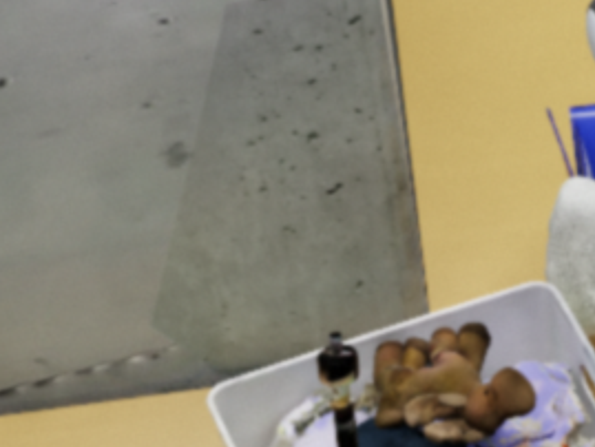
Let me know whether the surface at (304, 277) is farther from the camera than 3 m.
Yes

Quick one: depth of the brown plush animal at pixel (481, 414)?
4.28 m

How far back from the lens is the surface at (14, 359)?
4.65 m

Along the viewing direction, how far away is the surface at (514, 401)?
4.27 m

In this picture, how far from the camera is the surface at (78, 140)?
4.46 m

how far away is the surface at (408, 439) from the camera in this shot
4.34 m

